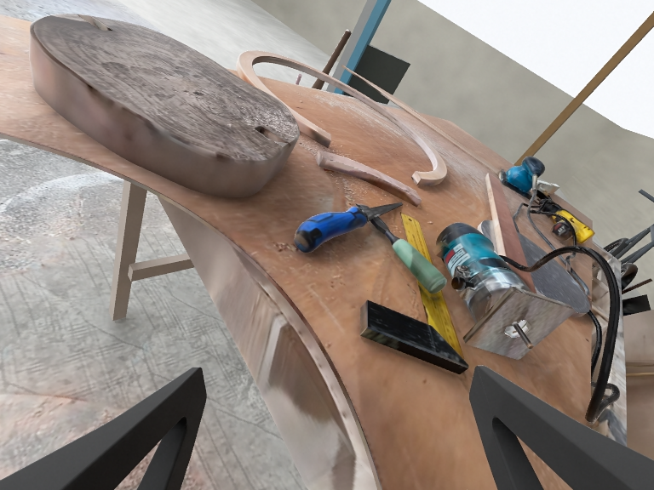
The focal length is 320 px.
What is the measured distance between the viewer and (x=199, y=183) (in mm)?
346

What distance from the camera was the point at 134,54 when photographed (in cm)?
39.9

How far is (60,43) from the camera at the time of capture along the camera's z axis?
335mm

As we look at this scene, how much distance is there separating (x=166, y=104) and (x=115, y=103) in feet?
0.171

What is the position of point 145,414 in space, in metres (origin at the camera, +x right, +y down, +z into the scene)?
(-0.043, 0.040, 0.076)

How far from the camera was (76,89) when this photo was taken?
1.035 feet

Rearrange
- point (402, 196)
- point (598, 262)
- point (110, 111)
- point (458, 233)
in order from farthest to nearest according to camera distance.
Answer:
point (402, 196) > point (458, 233) > point (598, 262) > point (110, 111)

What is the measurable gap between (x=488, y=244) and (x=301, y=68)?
83.8cm

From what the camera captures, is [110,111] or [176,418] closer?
[176,418]

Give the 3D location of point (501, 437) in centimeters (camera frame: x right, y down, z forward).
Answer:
(4.9, 5.4, 9.1)

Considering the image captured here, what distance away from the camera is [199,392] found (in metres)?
0.105

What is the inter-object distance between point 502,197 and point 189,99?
853 millimetres

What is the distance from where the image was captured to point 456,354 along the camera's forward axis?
0.334 m

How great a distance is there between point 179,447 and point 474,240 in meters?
0.443

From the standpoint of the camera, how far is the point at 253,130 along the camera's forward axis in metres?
0.402

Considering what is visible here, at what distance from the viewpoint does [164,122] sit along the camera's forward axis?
1.055 ft

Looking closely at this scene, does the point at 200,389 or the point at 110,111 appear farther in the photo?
the point at 110,111
